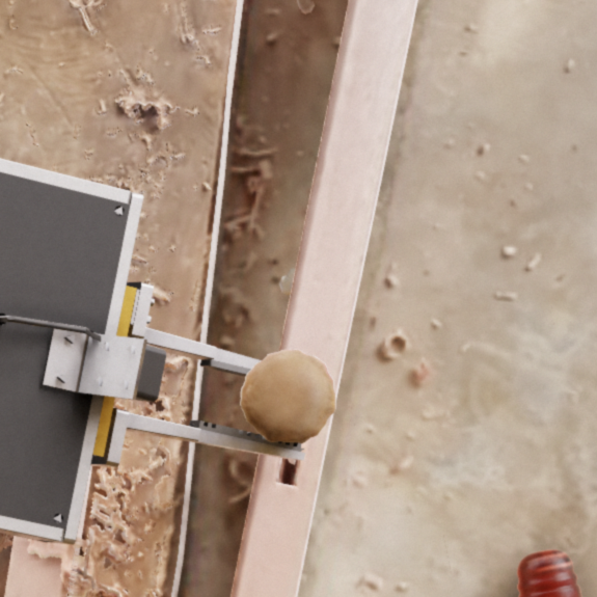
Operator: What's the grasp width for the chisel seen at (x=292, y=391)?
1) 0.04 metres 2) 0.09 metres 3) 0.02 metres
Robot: 1)
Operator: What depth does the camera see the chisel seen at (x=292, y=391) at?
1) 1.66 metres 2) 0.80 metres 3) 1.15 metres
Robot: 1)
